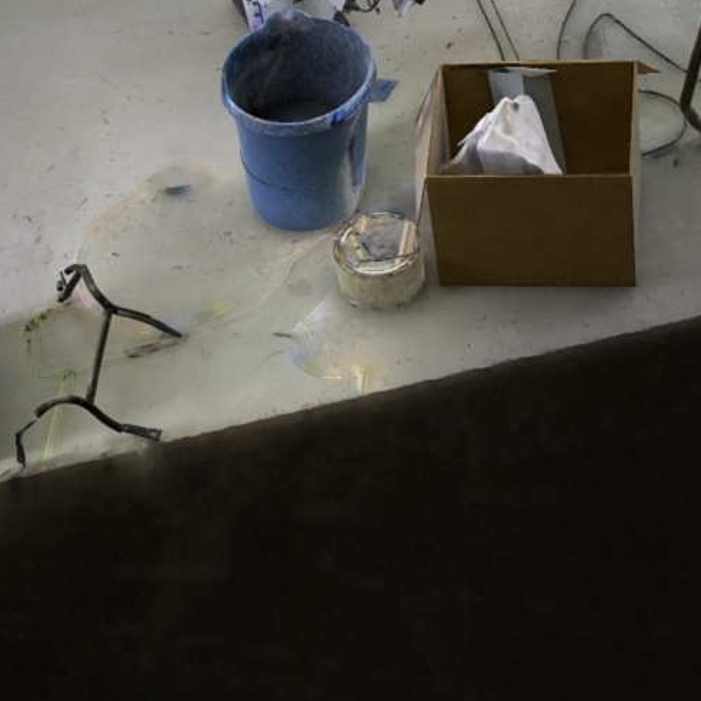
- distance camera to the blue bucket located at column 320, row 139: 4.49 m
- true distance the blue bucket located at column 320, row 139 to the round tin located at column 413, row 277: 0.29 m
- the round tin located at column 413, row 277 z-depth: 4.52 m
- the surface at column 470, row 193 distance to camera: 4.37 m
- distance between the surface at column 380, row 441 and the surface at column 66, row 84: 1.12 m
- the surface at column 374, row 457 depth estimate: 4.32 m
